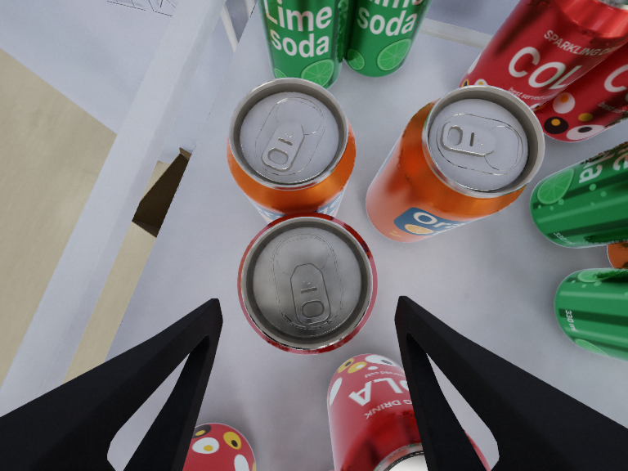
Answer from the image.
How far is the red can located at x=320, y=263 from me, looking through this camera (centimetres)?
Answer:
11.4 centimetres
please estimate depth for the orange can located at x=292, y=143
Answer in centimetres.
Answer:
12.2 centimetres
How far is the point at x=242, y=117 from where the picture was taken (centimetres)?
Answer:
12.6 centimetres
